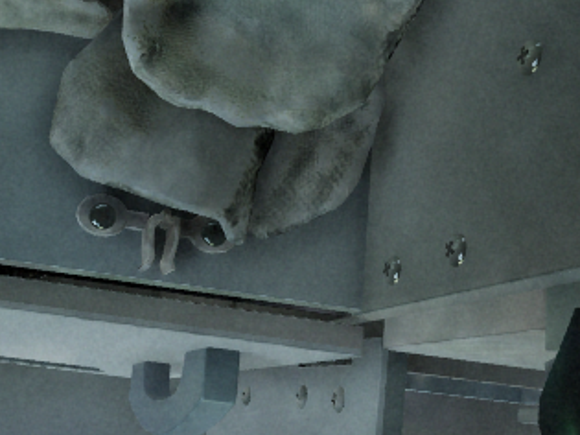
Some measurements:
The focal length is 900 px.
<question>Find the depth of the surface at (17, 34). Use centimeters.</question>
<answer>Around 24.0 centimetres.</answer>
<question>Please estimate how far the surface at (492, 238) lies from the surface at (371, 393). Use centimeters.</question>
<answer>They're about 8.4 centimetres apart.</answer>
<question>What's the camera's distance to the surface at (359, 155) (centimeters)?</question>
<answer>The camera is 25.1 centimetres from the surface at (359, 155).</answer>
